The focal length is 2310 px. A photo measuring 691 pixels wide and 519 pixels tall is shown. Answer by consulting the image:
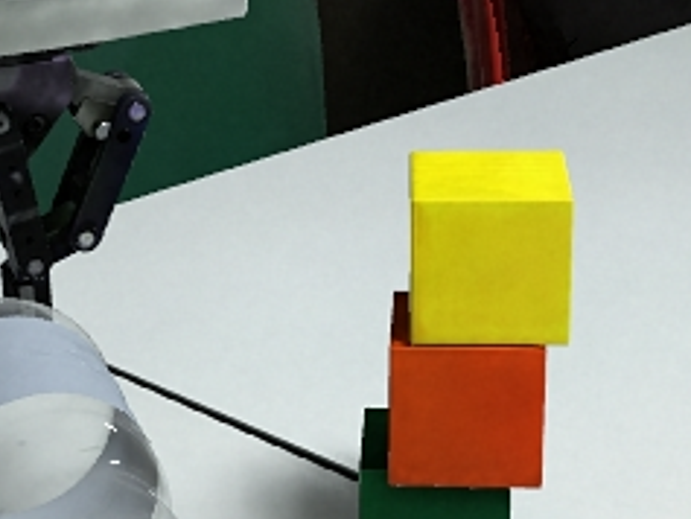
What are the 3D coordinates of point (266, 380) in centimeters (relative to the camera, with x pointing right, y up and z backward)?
(-3.3, -5.0, -96.5)

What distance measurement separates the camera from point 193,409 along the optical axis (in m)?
0.947

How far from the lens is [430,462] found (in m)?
0.755

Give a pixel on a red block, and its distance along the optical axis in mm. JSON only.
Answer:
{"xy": [485, 430], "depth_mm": 750}

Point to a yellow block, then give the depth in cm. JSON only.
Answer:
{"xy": [488, 199], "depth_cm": 72.2}

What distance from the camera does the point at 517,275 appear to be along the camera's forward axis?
73.1 cm

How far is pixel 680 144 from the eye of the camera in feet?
4.112

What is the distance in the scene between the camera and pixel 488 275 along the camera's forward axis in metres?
0.731

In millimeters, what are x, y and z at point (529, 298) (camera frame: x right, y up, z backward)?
(57, -12, -733)

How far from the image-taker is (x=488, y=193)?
0.727 metres

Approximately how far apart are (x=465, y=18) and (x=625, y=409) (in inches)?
35.14

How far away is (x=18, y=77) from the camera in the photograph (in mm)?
736

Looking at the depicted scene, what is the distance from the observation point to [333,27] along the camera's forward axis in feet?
7.290
